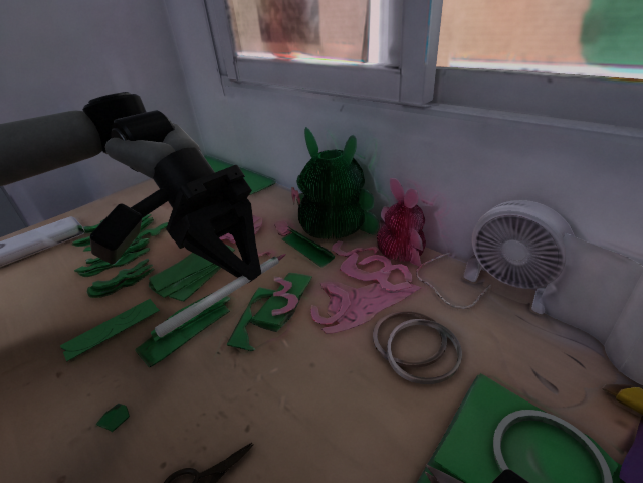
Q: what is distance of the small white desk fan @ (506, 254) to the camera
A: approximately 460 millimetres
Q: How far away from the viewer does the white power strip @ (57, 236) sit?
A: approximately 689 millimetres
Q: Estimate the distance between the camera and the green pleated paper animal @ (339, 206).
A: approximately 609 millimetres
Q: What's the spatial distance between the spot at (203, 318) and the small white desk fan @ (506, 254)?
A: approximately 411 millimetres
